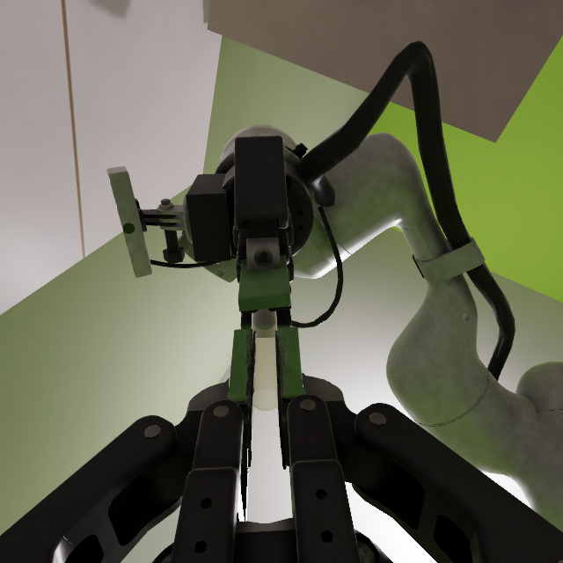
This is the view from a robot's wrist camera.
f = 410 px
the spot at pixel column 544, row 481 along-axis distance ahead of gripper = 13.1 cm
L/R of the spot at pixel column 432, row 327 w.r.t. gripper = right
tool tip to the spot at pixel column 245, row 149 along axis = 10.3 cm
forward reach from the jaw tips to the spot at pixel column 432, row 327 = 24.0 cm
the spot at pixel column 245, row 149 vert. offset from the gripper axis, wrist cam = up: 6.0 cm
Vertical TCP aim correction toward the spot at pixel column 544, row 481 (wrist cam) = down
